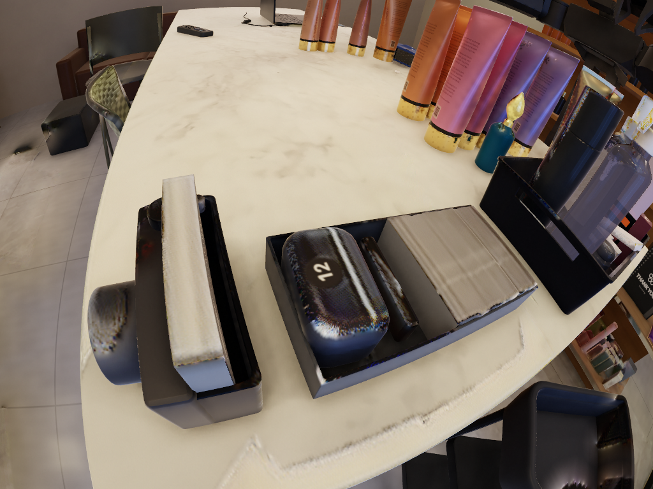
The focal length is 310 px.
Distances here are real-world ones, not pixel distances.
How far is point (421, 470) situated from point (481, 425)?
1.456ft

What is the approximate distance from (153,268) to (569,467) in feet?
2.34

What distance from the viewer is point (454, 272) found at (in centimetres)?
17.9

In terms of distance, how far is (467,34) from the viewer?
0.921ft

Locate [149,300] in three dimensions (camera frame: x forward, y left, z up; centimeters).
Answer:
(11.0, 7.2, -2.3)

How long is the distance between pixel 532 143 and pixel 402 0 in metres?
0.41

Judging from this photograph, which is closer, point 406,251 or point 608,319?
point 406,251

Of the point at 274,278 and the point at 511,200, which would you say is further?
the point at 511,200

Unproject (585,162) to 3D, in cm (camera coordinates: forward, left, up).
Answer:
(19.2, -22.3, 7.1)

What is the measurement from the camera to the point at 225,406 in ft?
0.36

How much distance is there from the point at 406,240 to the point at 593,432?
0.68 meters

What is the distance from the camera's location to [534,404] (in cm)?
35.5

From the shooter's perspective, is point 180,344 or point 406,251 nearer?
point 180,344

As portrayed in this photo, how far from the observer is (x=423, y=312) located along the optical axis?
18.1cm

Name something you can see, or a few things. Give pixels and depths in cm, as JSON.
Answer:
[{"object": "black tray", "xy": [402, 355], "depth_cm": 14.2}, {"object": "trigger spray bottle", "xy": [622, 168], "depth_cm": 15.6}, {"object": "black spray can", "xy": [571, 168], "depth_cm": 20.3}, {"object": "black case", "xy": [332, 314], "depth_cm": 13.6}, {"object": "black container", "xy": [579, 274], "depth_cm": 19.5}, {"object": "orange lotion tube", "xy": [396, 14], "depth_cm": 52.5}]

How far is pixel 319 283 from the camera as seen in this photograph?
14.7 cm

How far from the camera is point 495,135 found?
32.2 cm

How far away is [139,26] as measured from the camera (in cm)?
117.0
